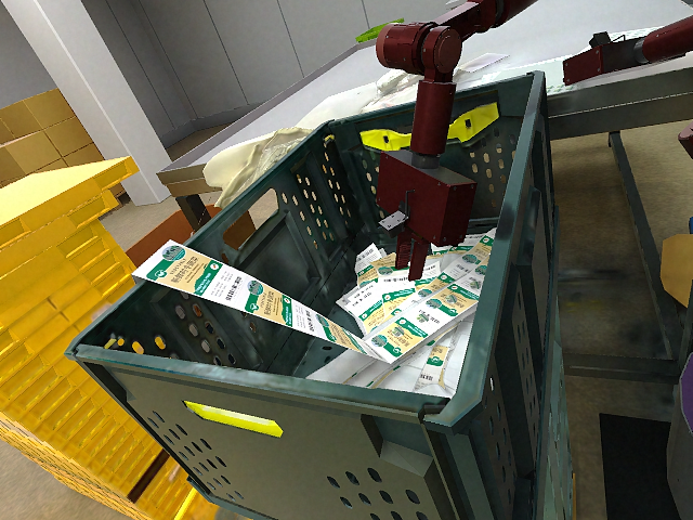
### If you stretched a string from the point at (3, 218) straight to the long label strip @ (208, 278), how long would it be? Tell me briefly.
Looks like 64.8 cm.

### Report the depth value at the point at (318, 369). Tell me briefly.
63.9 cm from the camera.

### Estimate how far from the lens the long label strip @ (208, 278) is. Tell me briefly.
About 49.6 cm.

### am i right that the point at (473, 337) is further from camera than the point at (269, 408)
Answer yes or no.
no

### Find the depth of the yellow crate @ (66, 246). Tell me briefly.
About 87.8 cm.

